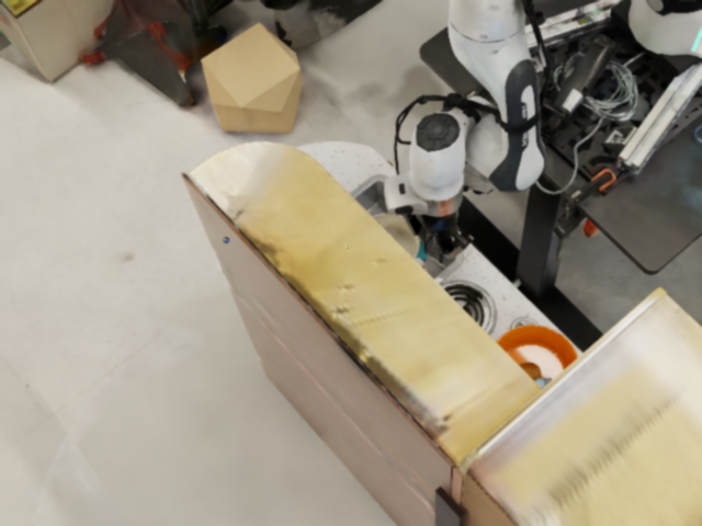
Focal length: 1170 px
* **the tan polyhedron at (257, 71) z distance from camera:** 2.84 meters.
* **the grey cable at (624, 75) depth:** 2.03 meters.
* **the spot at (191, 465) observed depth:** 2.63 meters.
* **viewer distance to the spot at (233, 466):** 2.62 meters.
